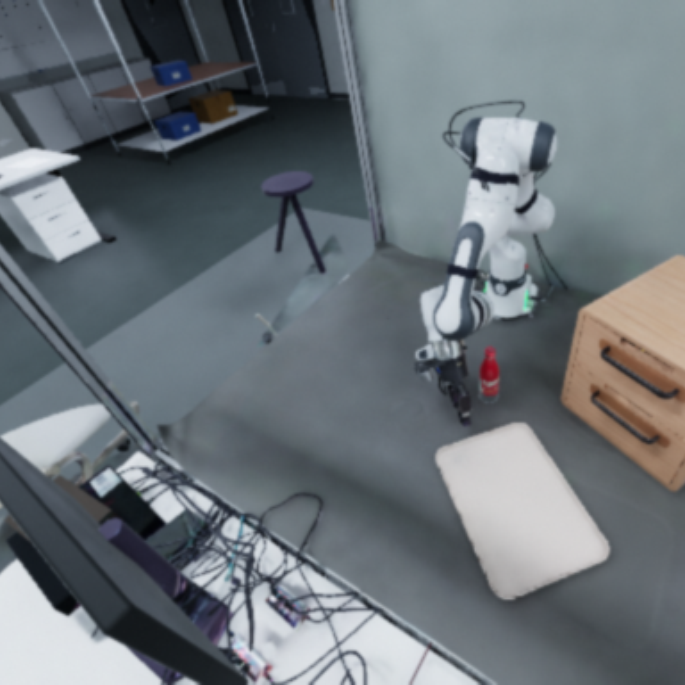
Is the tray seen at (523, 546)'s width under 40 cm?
yep
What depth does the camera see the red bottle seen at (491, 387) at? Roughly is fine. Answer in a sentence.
It's 120 cm away.
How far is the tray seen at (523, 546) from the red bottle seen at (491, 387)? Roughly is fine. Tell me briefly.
Straight line: 41 cm.
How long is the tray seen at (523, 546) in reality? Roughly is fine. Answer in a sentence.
It measures roughly 38 cm.
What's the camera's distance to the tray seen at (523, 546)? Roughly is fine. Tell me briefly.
About 94 cm from the camera.
